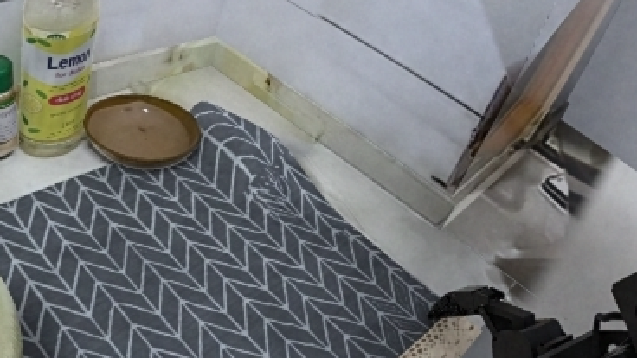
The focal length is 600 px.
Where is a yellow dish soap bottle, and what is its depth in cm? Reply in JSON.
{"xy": [45, 28], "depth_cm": 53.7}
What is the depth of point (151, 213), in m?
0.621
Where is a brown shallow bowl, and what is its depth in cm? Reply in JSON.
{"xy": [120, 130], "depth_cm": 71.1}
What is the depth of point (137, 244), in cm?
58.1
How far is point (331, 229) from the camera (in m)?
0.692
